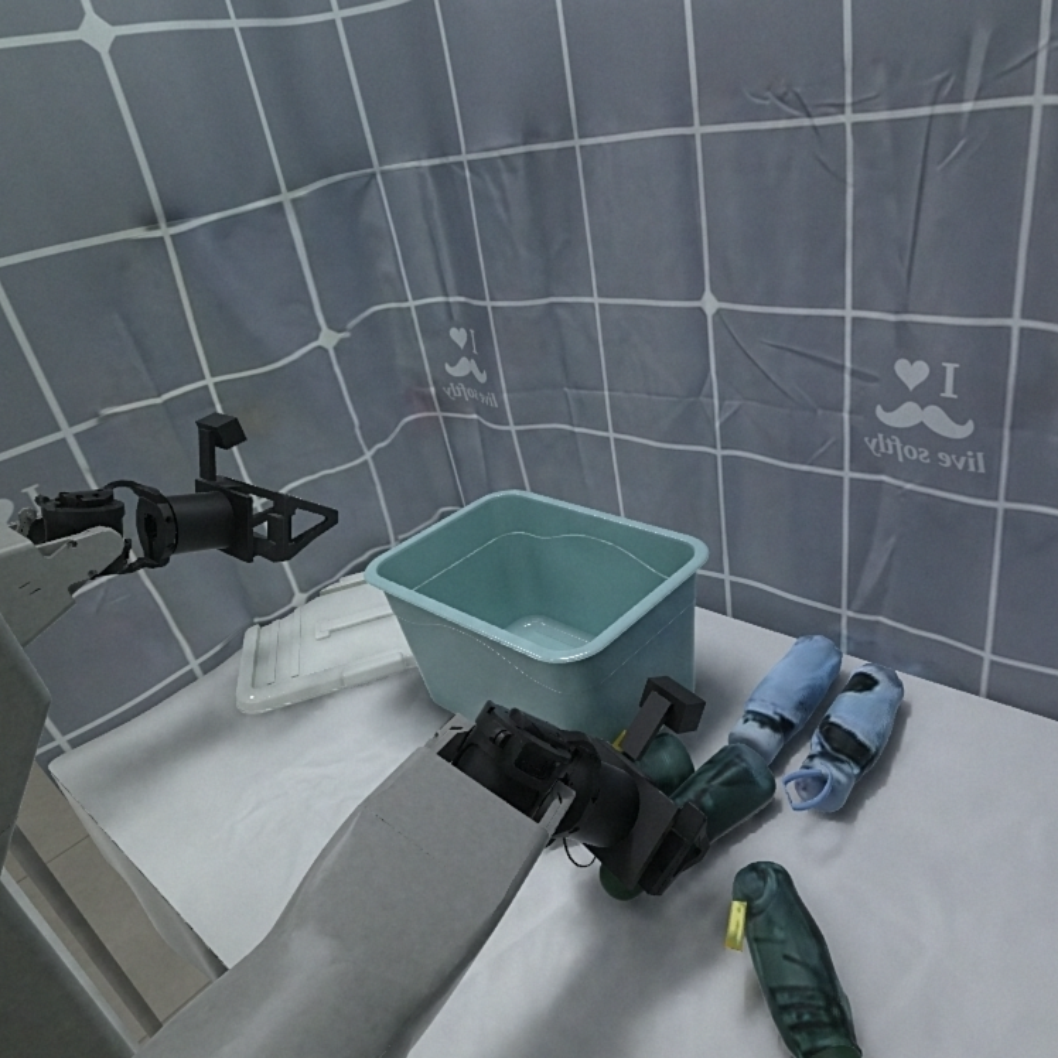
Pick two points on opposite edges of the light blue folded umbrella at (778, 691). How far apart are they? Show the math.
Physical size ≈ 5.7 cm
Edges: (762, 679), (810, 715)
Size in pixels = √((810 − 762)² + (715 − 679)²) = 60 px
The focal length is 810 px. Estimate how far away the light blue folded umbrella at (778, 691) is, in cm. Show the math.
Distance from the camera = focal length × physical size ÷ size in pixels = 810 × 5.7 ÷ 60 = 77.0 cm
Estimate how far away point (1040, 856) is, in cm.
64.4
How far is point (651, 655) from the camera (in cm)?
75.8
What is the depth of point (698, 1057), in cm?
54.7
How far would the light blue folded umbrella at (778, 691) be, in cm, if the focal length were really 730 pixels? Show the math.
Distance from the camera = focal length × physical size ÷ size in pixels = 730 × 5.7 ÷ 60 = 69.3 cm
